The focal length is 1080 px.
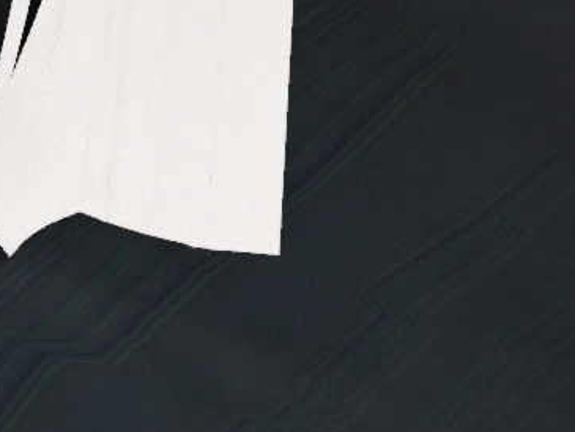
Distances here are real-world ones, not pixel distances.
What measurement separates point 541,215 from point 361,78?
3.33 inches

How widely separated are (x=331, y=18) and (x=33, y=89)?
0.116m

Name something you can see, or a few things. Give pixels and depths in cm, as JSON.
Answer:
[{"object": "white sheet", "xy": [241, 81], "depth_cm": 40.1}]

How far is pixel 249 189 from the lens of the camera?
1.277 ft

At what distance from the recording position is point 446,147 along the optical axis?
409 mm

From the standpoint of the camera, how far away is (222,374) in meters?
0.371

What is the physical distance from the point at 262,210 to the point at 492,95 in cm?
10.2

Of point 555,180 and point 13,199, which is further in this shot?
point 555,180

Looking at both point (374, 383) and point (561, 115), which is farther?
point (561, 115)

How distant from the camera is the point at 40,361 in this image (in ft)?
1.191

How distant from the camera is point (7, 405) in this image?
1.172ft

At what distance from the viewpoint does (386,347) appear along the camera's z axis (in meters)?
0.384

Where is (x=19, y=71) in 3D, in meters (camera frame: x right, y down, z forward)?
(-0.097, -0.052, 0.387)

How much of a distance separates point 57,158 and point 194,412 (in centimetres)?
10.1

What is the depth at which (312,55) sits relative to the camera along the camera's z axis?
0.410m

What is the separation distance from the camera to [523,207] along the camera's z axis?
16.04 inches

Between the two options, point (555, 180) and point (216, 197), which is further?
point (555, 180)

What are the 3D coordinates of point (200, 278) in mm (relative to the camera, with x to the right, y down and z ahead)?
(-31, 22, 379)
